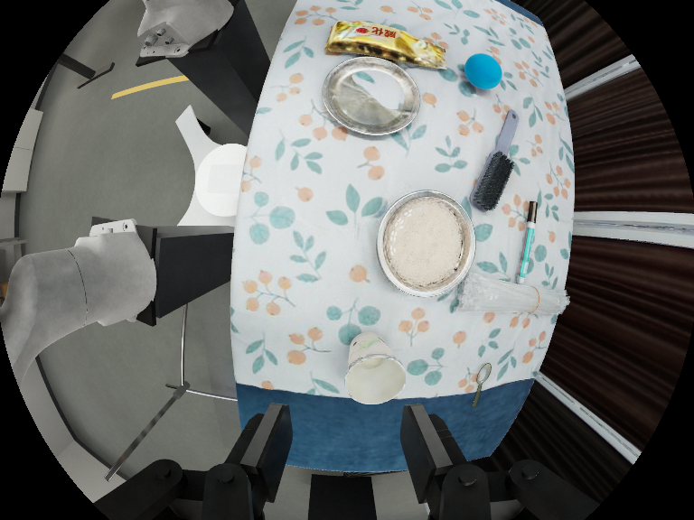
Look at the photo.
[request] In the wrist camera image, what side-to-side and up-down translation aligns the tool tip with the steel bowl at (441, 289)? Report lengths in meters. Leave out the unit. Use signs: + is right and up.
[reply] [+0.12, +0.02]
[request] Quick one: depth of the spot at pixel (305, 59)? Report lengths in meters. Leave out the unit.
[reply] 0.28
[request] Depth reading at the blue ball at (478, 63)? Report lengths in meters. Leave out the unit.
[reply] 0.24
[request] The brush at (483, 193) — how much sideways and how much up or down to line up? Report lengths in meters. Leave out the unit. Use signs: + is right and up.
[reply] [+0.19, +0.15]
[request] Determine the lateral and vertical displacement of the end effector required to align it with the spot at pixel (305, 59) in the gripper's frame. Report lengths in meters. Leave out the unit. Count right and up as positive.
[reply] [-0.06, +0.36]
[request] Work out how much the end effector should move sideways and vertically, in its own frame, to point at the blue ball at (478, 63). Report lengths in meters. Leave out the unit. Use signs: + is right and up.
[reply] [+0.19, +0.35]
